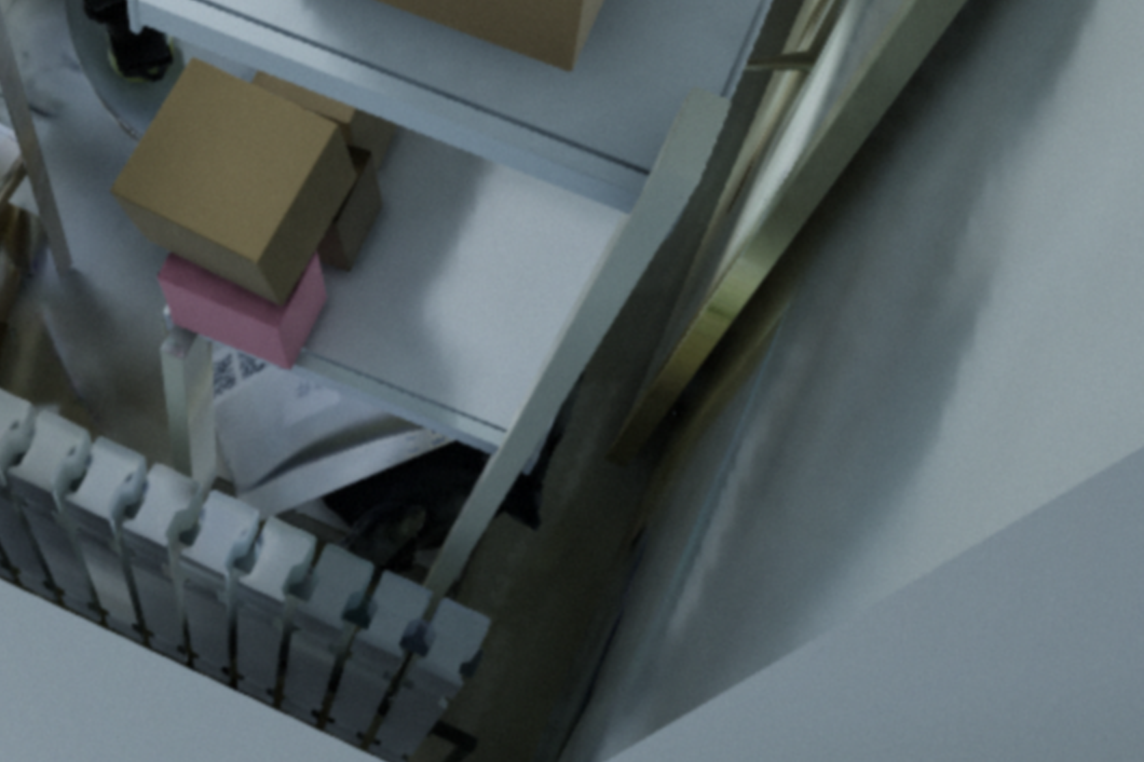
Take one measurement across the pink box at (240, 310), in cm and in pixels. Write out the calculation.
Physical size ≈ 14.9 cm
Edges: (170, 311), (321, 309)
Apparent size = √((321 − 170)² + (311 − 309)²) = 151 px
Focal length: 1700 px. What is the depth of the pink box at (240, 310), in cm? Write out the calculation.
Depth = focal length × physical size ÷ apparent size = 1700 × 14.9 ÷ 151 = 167.7 cm
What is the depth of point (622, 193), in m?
1.124
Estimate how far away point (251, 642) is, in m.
2.104
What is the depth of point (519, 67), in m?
1.147
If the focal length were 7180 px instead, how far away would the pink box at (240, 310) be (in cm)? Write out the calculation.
Depth = focal length × physical size ÷ apparent size = 7180 × 14.9 ÷ 151 = 708.5 cm
